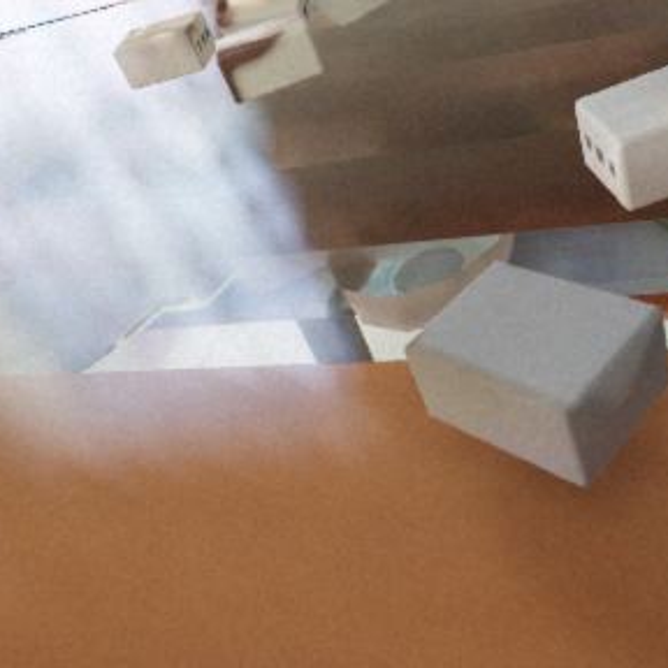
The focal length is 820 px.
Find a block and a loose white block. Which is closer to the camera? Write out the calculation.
Block: at (576, 374), depth ≈ 11.3 cm
Loose white block: at (267, 61), depth ≈ 27.5 cm
Depths: 11.3 < 27.5
Closer: block
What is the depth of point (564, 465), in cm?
11.7
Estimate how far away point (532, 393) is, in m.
0.113
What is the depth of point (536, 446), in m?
0.119
